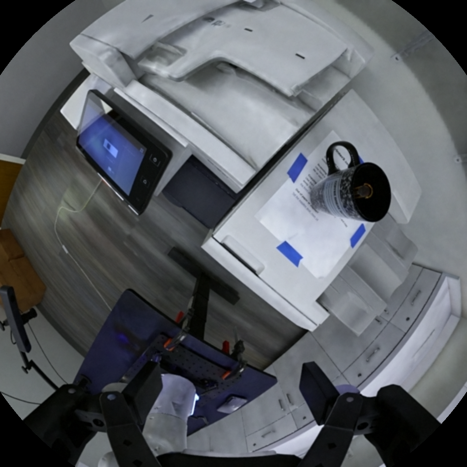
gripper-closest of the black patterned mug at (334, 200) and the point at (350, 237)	black patterned mug at (334, 200)
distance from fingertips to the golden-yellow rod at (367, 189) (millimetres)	234
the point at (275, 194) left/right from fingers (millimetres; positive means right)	+83
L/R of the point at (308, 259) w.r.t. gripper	right
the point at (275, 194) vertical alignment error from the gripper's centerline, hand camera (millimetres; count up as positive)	+193
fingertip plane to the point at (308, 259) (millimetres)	283
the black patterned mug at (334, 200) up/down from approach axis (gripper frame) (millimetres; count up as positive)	+156
